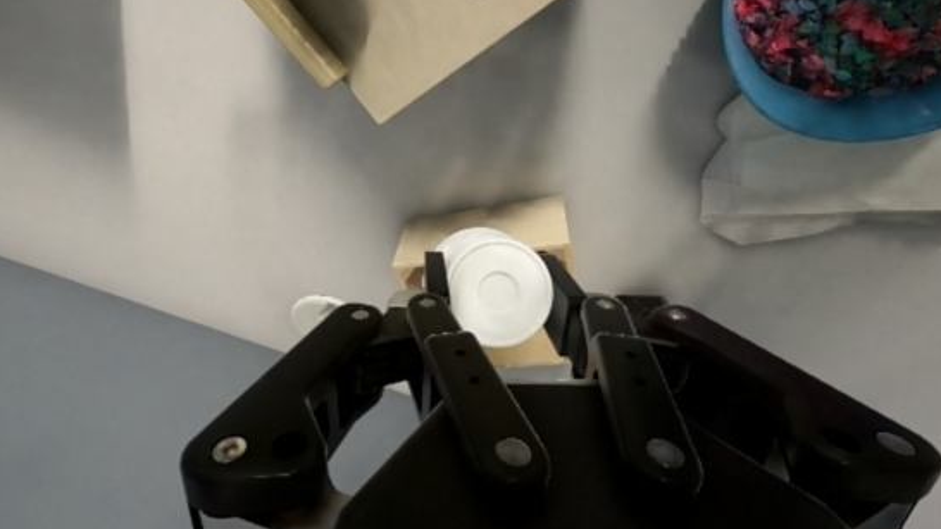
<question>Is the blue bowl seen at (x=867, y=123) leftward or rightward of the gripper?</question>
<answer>For the blue bowl seen at (x=867, y=123), it's right.</answer>
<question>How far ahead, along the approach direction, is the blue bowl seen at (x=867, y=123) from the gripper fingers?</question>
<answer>7.6 centimetres or so.</answer>
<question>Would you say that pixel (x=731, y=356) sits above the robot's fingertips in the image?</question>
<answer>No.</answer>
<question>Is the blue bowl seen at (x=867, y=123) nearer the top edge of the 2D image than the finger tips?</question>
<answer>Yes.</answer>
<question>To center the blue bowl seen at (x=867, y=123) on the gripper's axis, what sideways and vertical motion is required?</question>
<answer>It's 21.4 centimetres to the right and 4.9 centimetres up in the gripper's frame.</answer>
